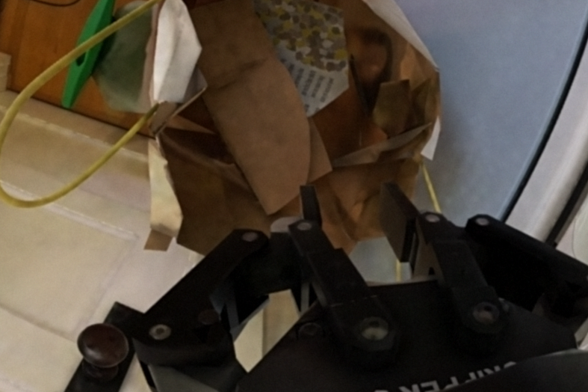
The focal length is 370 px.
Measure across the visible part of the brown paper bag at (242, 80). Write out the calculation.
Real size ≈ 19.7 cm
Edge pixels: (206, 5), (298, 194)
Apparent size = √((298 − 206)² + (194 − 5)²) = 210 px
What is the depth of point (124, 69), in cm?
60.2
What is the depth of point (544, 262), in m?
0.09
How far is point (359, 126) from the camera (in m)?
0.42
